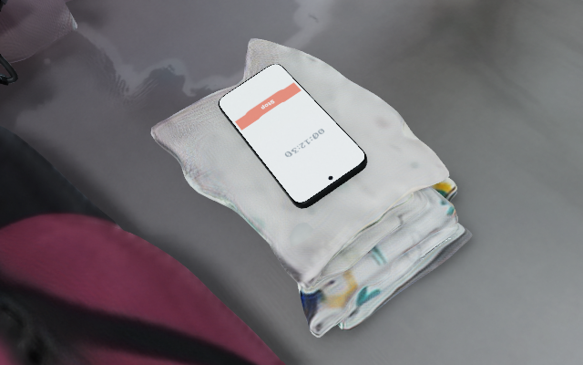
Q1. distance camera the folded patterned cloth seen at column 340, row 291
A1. Maybe 53.5 centimeters.

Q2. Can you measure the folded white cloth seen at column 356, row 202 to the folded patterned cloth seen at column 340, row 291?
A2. Looks like 7.0 centimeters.

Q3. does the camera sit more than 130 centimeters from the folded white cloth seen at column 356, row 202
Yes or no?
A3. No.

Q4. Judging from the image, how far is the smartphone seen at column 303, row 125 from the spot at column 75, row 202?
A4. I'd say 20.2 centimeters.

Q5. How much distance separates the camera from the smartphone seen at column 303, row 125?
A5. Around 58.4 centimeters.

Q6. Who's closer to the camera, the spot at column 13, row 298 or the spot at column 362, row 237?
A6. The spot at column 13, row 298, it seems.

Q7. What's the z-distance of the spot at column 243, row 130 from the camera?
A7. Maybe 60.2 centimeters.

